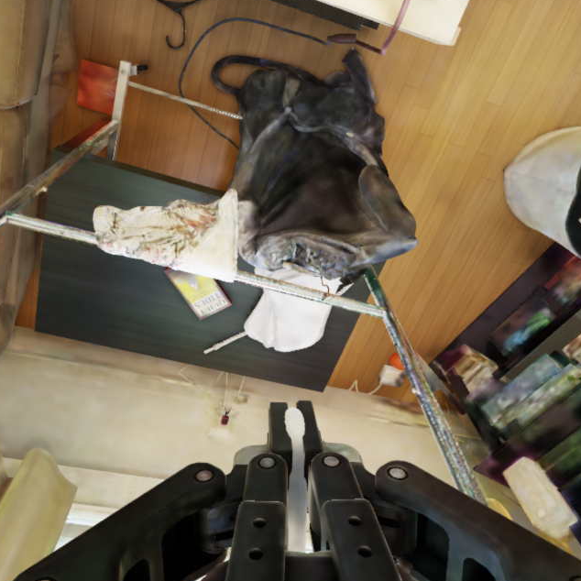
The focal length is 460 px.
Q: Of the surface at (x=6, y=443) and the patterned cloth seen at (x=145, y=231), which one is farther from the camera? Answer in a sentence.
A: As for the patterned cloth seen at (x=145, y=231) and the surface at (x=6, y=443), the farther away is the surface at (x=6, y=443).
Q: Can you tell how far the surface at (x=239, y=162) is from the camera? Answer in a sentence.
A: The surface at (x=239, y=162) appears at a camera distance of 120cm.
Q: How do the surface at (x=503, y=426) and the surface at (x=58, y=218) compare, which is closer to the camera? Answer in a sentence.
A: Between the surface at (x=503, y=426) and the surface at (x=58, y=218), the one that comes first in depth is the surface at (x=58, y=218).
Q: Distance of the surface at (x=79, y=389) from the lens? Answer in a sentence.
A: Along the camera's viewing axis, the surface at (x=79, y=389) is 170cm out.
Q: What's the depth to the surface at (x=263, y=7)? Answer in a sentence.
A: In this image, the depth of the surface at (x=263, y=7) is roughly 134cm.
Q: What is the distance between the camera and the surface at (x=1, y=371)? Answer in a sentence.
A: The camera sees the surface at (x=1, y=371) at a depth of 165cm.
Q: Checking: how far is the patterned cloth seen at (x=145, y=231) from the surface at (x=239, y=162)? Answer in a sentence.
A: The real-world distance between the patterned cloth seen at (x=145, y=231) and the surface at (x=239, y=162) is approximately 46cm.
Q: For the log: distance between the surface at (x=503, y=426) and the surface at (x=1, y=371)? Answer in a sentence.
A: The straight-line distance between the surface at (x=503, y=426) and the surface at (x=1, y=371) is 184cm.
